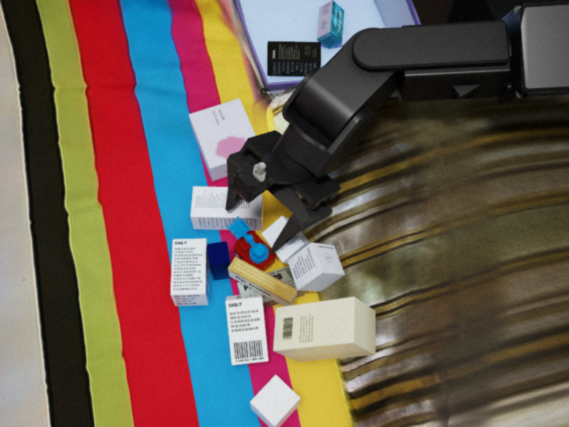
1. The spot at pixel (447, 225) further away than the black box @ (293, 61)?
No
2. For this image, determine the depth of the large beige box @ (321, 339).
The large beige box @ (321, 339) sits about 698 mm away.
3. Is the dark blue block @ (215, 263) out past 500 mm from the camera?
Yes
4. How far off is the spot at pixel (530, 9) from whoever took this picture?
The camera is 620 mm from the spot at pixel (530, 9).
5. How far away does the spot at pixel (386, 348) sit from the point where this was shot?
The depth is 716 mm.
